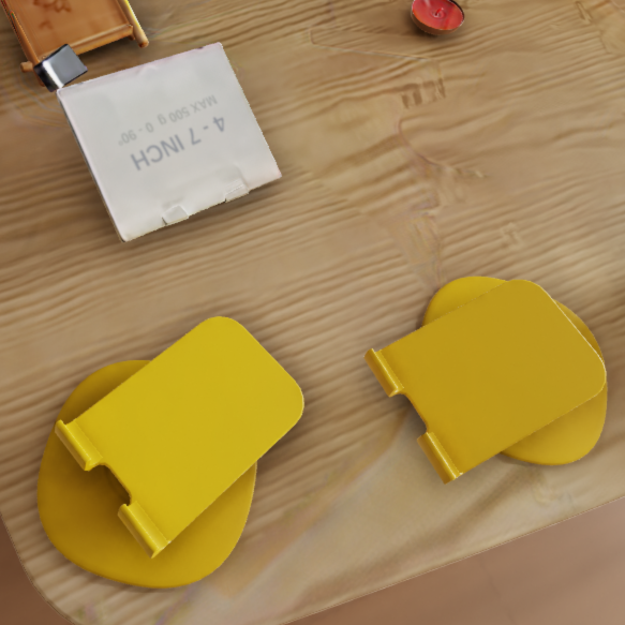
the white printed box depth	32 cm
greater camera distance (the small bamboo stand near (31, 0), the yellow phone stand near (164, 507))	the small bamboo stand
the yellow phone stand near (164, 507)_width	9 cm
